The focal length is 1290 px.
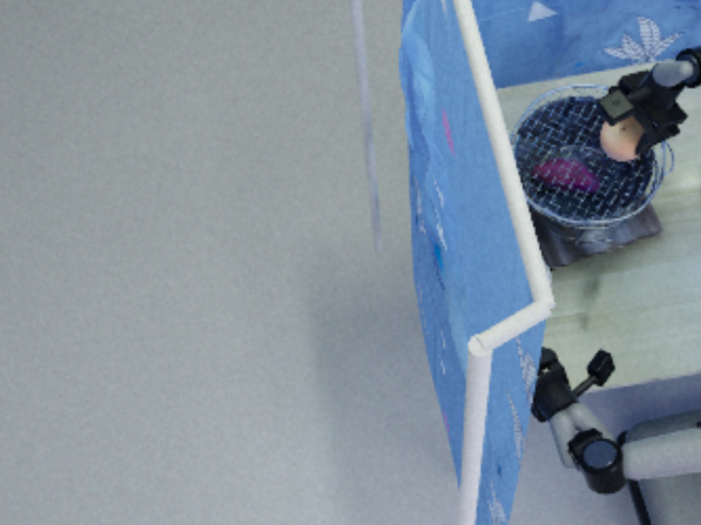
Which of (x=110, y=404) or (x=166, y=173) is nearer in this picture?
(x=110, y=404)

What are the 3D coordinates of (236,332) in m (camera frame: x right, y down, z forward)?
(-0.267, 0.164, 3.025)

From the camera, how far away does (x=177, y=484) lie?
2880 millimetres

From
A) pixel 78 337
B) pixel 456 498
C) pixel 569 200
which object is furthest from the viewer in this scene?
pixel 78 337

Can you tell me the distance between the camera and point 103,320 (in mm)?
3059

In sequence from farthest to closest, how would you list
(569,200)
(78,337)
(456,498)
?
(78,337)
(456,498)
(569,200)

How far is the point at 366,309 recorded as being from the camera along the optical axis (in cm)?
302.9

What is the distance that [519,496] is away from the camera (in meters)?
2.823

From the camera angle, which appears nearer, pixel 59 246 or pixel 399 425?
pixel 399 425

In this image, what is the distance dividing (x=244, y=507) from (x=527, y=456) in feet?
2.071

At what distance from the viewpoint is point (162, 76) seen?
334.1 centimetres

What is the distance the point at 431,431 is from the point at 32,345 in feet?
3.139

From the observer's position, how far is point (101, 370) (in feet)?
9.859

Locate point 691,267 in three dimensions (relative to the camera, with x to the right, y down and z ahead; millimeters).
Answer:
(584, 9, 2222)

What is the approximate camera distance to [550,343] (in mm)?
2180

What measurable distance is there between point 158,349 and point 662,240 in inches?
50.26

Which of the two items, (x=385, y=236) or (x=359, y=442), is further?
(x=385, y=236)

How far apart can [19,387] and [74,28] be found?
1.007 metres

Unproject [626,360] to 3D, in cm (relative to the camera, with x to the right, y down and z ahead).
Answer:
(45.8, 16.2, 215.9)

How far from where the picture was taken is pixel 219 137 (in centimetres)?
325.2

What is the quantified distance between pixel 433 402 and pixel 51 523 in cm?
88.7

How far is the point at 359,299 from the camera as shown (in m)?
3.042

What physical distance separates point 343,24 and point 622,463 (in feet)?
5.928
